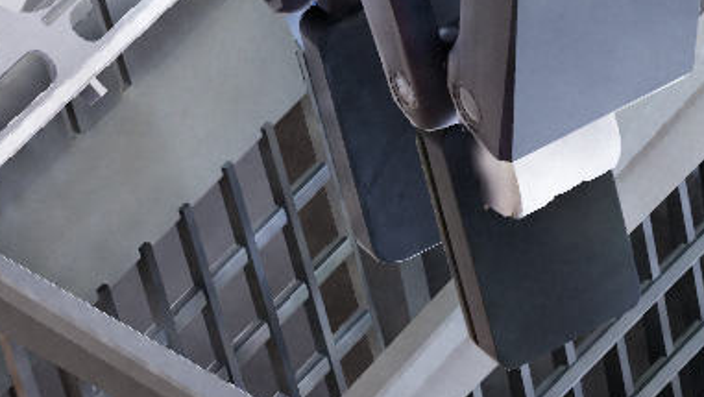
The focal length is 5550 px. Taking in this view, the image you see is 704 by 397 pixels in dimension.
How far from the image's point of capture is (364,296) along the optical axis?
890 millimetres

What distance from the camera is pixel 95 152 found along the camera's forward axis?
0.827 m

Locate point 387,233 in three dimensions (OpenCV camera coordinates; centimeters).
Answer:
(0.5, 0.5, 71.9)

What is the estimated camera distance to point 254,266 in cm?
86.3

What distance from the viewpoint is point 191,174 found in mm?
847

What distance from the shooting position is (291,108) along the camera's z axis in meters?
0.865

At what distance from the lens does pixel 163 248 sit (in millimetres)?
1052

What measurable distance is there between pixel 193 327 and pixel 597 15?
398mm

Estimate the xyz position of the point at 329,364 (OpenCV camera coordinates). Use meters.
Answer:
(-0.004, 0.026, 0.884)

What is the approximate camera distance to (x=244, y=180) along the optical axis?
1.065 m

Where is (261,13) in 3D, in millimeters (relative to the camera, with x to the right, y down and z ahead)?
(-14, -28, 855)

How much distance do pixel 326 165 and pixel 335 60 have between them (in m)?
0.172

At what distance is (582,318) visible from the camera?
2.290 feet

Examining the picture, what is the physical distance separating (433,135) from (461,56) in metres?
0.032

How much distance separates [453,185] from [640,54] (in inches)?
1.62

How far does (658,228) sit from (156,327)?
0.257 ft

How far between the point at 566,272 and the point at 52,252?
148mm

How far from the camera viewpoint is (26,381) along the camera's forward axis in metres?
0.799
